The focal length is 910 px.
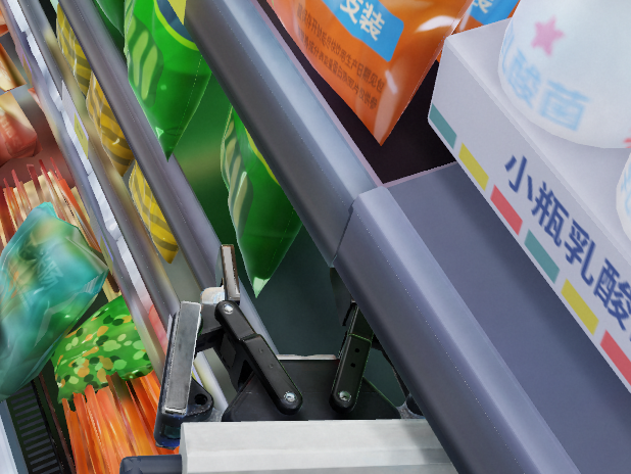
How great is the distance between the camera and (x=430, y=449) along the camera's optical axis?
30.0 centimetres

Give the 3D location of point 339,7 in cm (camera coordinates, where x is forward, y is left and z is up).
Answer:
(29.9, -0.8, 7.6)

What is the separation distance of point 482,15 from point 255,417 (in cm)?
19.7

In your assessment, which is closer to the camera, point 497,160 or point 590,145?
point 590,145

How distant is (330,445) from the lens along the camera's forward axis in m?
0.293

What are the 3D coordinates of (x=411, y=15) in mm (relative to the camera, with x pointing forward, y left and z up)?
(280, -30, 68)

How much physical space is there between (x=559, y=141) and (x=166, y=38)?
346 mm

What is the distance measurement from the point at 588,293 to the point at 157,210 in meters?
0.595

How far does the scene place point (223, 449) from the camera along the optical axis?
0.927 ft

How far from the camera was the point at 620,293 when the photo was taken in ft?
0.784

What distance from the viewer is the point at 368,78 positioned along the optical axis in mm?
300

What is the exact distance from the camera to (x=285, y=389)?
403 millimetres

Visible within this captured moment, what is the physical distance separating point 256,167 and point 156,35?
5.05 inches

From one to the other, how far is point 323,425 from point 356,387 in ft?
0.369

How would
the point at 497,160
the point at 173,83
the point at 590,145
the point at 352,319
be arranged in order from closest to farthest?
the point at 590,145 < the point at 497,160 < the point at 352,319 < the point at 173,83

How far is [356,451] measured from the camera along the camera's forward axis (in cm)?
29.3

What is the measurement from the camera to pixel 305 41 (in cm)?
31.9

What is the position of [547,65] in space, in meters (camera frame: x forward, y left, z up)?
(0.245, -0.063, 0.046)

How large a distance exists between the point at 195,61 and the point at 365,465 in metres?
0.324

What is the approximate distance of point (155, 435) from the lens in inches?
15.85

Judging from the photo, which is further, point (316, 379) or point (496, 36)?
point (316, 379)

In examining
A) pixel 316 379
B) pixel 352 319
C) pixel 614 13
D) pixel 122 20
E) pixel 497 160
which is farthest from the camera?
pixel 122 20
